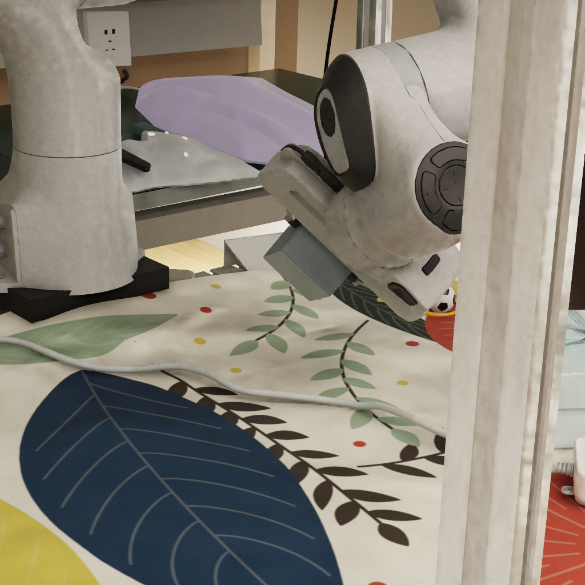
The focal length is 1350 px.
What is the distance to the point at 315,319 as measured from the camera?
1.449 meters

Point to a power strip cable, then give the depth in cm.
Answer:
(412, 417), 118.2 cm

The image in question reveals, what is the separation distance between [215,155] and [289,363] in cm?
71.5

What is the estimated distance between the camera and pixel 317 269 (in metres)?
1.293

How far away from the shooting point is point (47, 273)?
137.0cm

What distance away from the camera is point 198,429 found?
1.190m

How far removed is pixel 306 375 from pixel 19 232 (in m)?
0.325

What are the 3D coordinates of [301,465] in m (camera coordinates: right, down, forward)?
(0.008, 0.145, 1.128)

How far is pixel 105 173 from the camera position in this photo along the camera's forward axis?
4.484 feet

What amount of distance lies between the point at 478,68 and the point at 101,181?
946mm

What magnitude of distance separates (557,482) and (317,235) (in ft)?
1.049

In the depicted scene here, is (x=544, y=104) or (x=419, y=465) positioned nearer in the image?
(x=544, y=104)

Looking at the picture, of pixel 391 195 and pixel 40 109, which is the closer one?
pixel 391 195

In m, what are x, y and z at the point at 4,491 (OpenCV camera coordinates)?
(-0.229, 0.158, 1.074)

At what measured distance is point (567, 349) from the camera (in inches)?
47.07

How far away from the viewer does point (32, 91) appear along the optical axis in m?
1.320

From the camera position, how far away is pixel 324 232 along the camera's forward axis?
124.3cm
